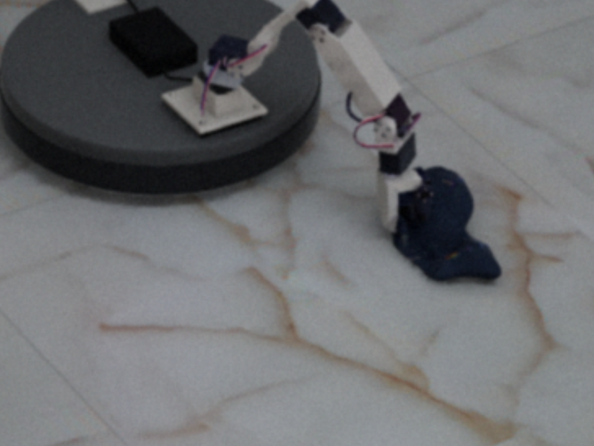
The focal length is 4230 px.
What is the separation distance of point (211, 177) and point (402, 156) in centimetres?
21.9

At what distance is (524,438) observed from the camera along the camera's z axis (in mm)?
4232

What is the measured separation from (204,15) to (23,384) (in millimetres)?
602

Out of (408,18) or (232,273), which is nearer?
(232,273)

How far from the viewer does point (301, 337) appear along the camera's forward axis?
14.316 ft

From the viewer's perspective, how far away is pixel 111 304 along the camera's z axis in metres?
4.41

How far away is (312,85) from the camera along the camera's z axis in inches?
181.42

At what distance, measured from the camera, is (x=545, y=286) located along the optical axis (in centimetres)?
444.2

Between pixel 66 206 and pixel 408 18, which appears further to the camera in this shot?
pixel 408 18

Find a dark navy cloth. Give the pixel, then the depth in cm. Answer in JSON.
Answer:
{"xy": [467, 255], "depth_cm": 443.2}

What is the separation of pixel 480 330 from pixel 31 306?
467mm

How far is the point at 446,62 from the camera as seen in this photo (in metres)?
4.79

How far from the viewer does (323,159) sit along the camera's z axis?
462.7 cm

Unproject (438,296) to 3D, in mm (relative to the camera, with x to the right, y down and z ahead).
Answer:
(147, 77, 4425)

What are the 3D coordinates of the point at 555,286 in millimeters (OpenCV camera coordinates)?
(271, 67, 4442)

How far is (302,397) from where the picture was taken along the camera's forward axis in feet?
14.04

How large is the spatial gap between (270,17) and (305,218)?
287 millimetres
